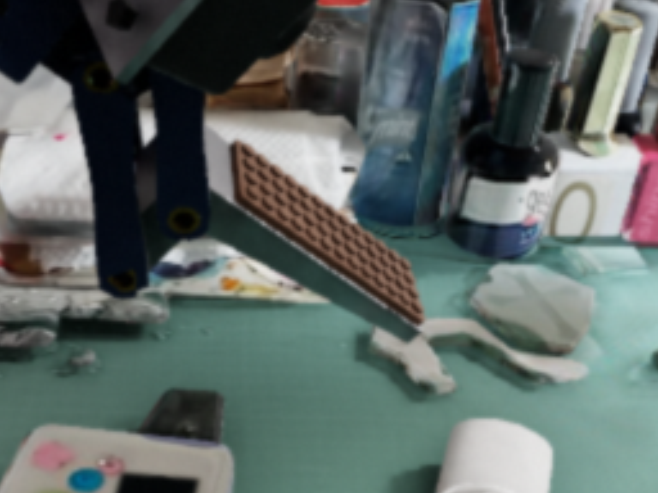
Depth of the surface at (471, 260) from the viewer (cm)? 35.5 cm
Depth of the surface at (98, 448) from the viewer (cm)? 23.9 cm
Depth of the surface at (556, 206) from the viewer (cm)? 36.7 cm
